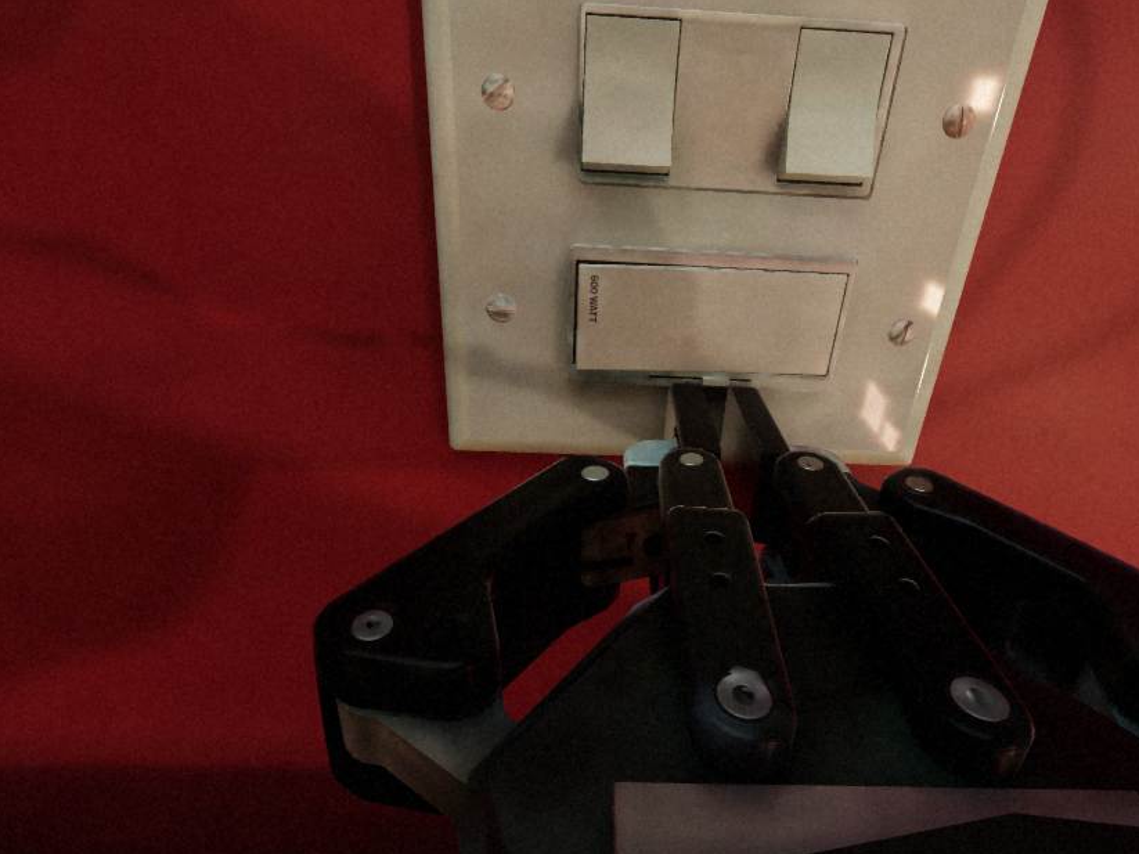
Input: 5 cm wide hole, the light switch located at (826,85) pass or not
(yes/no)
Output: yes
